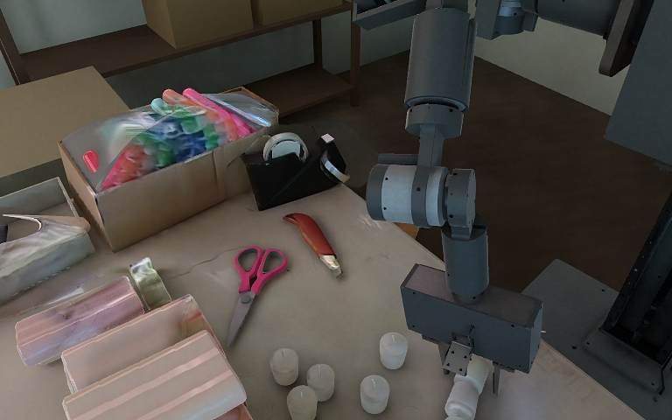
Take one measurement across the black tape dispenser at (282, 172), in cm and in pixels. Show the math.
Physical size ≈ 18.5 cm
Endpoints: (249, 183), (341, 155)
Apparent size = sqrt((341 - 249)^2 + (183 - 155)^2) = 96 px
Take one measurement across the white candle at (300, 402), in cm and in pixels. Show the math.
Physical size ≈ 3.7 cm
Endpoints: (287, 402), (316, 402)
Apparent size = 316 - 287 = 29 px
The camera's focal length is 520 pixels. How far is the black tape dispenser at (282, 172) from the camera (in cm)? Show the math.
Depth = focal length * physical size / apparent size = 520 * 18.5 / 96 = 100.2 cm
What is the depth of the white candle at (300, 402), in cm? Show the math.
Depth = focal length * physical size / apparent size = 520 * 3.7 / 29 = 66.3 cm
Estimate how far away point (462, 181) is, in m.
0.495
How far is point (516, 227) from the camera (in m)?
2.053
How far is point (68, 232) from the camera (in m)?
0.867
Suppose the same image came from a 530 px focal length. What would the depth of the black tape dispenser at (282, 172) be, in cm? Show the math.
Depth = focal length * physical size / apparent size = 530 * 18.5 / 96 = 102.1 cm
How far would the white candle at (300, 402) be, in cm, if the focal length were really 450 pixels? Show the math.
Depth = focal length * physical size / apparent size = 450 * 3.7 / 29 = 57.4 cm
